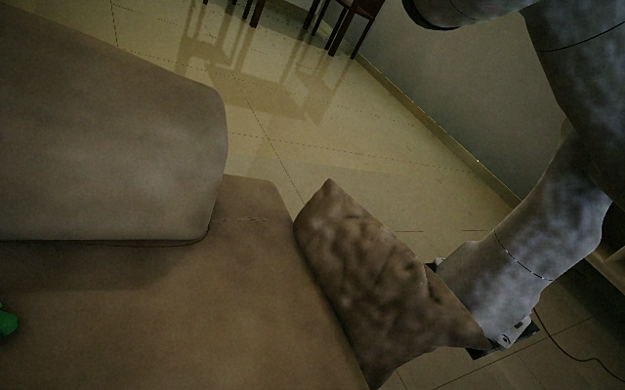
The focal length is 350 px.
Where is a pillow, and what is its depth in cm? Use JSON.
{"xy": [356, 268], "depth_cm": 56.3}
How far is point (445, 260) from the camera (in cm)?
64.5
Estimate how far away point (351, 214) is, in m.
0.612
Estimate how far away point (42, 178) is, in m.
0.380
